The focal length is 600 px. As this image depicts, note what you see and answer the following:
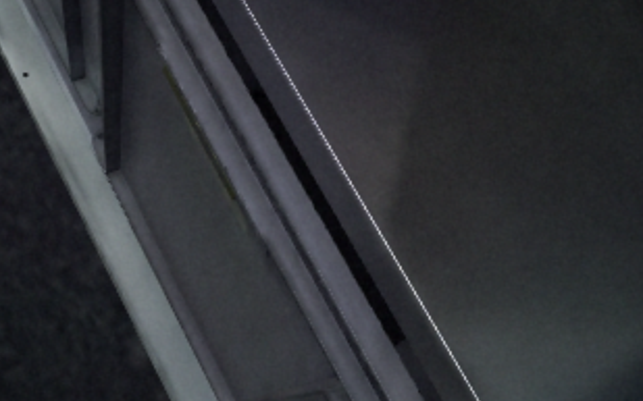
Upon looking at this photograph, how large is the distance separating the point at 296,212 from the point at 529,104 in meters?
0.117

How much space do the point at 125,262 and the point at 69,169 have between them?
13.4 cm

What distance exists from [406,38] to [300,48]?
51mm

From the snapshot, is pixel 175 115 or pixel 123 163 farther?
pixel 123 163

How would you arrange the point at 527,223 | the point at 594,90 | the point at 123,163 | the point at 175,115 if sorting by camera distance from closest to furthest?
the point at 527,223
the point at 594,90
the point at 175,115
the point at 123,163

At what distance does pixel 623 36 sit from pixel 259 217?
0.680 ft

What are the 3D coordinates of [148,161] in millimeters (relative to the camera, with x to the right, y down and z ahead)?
(-156, -36, 535)

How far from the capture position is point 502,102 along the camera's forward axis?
0.272 metres

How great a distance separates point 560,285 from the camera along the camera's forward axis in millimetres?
247

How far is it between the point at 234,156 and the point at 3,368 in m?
0.501

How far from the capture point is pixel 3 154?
735 millimetres

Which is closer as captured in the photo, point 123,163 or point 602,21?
point 602,21

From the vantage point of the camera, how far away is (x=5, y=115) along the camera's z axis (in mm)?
753

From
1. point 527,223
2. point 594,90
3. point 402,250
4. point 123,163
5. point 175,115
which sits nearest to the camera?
point 402,250

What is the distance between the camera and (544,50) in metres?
0.291

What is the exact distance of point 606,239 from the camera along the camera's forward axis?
0.262m

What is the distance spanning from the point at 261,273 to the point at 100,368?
15.61 inches

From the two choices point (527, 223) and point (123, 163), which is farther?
point (123, 163)

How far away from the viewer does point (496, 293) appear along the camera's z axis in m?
0.237

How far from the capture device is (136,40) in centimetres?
42.2

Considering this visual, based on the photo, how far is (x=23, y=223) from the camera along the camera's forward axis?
28.15 inches

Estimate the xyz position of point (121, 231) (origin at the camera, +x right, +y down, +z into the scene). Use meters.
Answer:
(-0.238, 0.037, 0.705)

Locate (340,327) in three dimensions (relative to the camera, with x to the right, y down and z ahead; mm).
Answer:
(9, 64, 303)
